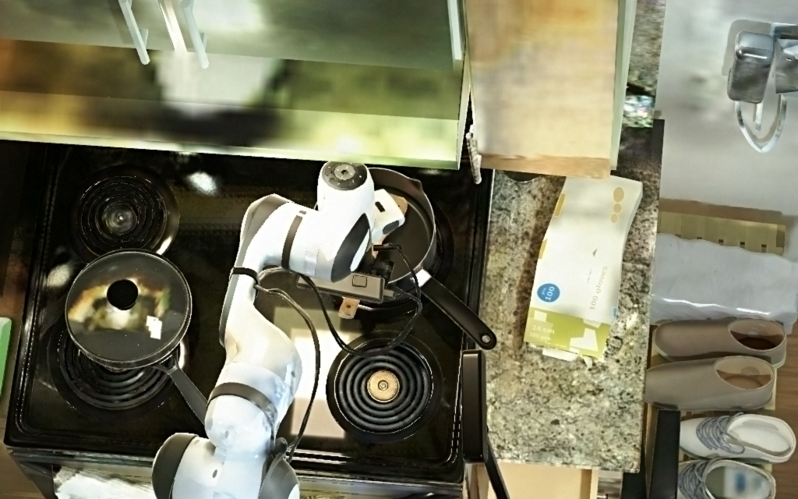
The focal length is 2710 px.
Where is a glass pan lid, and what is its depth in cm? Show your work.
Position in the image: (114, 295)
Edges: (64, 309), (188, 309)
Apparent size = 188 - 64 = 124 px
Actual size: about 20.4 cm
Distance = focal length * actual size / apparent size = 2710 * 20.4 / 124 = 445.8 cm
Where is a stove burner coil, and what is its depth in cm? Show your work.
Position in the image: (120, 225)
Edges: (77, 220), (162, 208)
Apparent size = sqrt((162 - 77)^2 + (220 - 208)^2) = 86 px
Actual size: about 14.5 cm
Distance = focal length * actual size / apparent size = 2710 * 14.5 / 86 = 456.9 cm
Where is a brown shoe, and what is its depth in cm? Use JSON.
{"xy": [696, 388], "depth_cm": 478.9}
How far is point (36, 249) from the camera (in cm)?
455.5
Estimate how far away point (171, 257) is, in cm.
454.5
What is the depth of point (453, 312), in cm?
437.7
